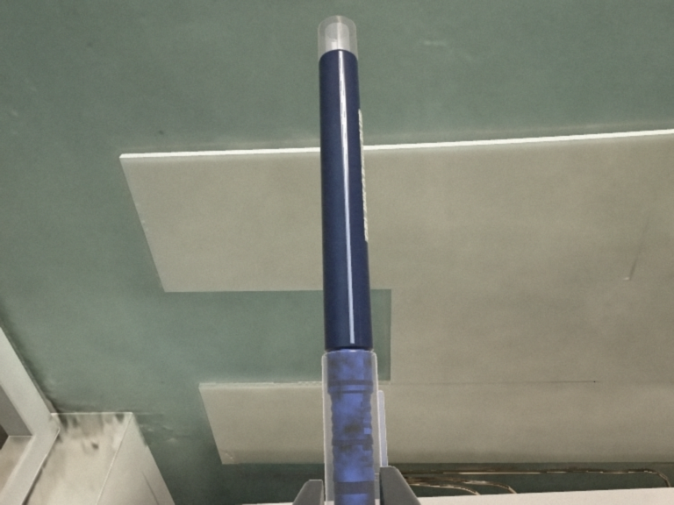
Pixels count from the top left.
Could you estimate how far the blue pen seen at (336, 67) is from the camera? Round it. Answer in a sentence.
It's about 0.13 m away.
Okay, the spot at (361, 223) versus the spot at (312, 497): which one's closer to the camera? Answer in a sentence.
The closer one is the spot at (312, 497).
What's the distance from my viewpoint to the spot at (361, 252)? Round it. Answer in a sentence.
The spot at (361, 252) sits about 0.12 m away.
what depth is the spot at (363, 273) at
Round it. Tell me briefly.
0.12 m from the camera.
Give me the direct distance from the blue pen seen at (336, 67) to the spot at (361, 223). Round it. Tell me briefly.
Estimated: 0.04 m.
How far away does the spot at (357, 280) sit from the point where this was shot? Round it. Answer in a sentence.
Its depth is about 0.12 m.
Work out how far the spot at (387, 504) is from the spot at (363, 273). Round it. Tell me briefly.
Roughly 0.05 m.
